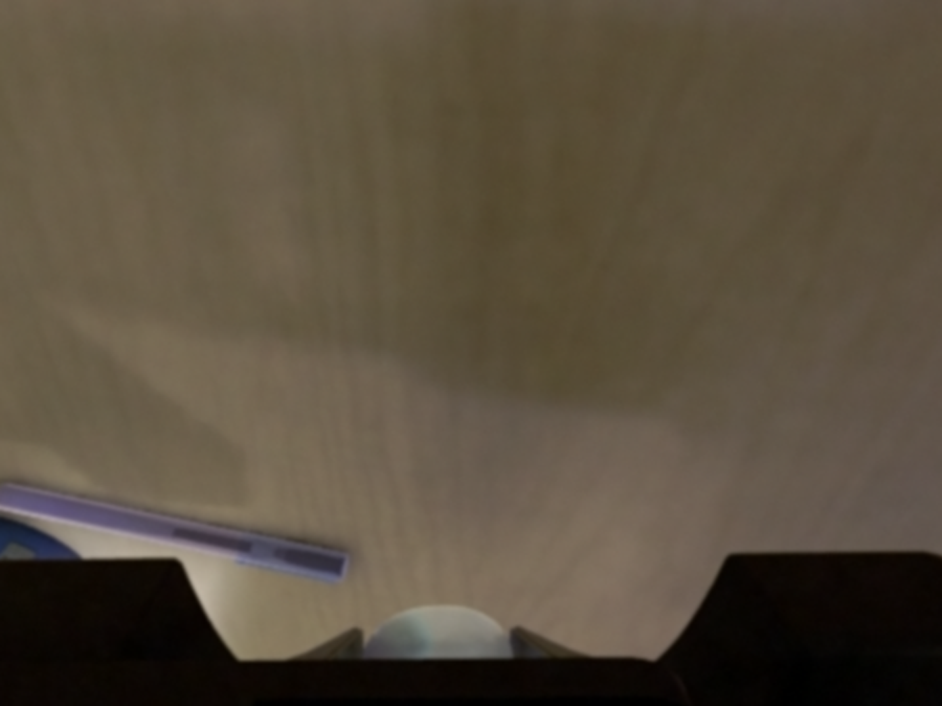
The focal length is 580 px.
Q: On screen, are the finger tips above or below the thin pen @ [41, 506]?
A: below
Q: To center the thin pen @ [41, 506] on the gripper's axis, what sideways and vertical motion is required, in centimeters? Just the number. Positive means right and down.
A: (-15.0, 1.2)
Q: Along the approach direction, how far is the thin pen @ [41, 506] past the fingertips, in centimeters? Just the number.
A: 7.3
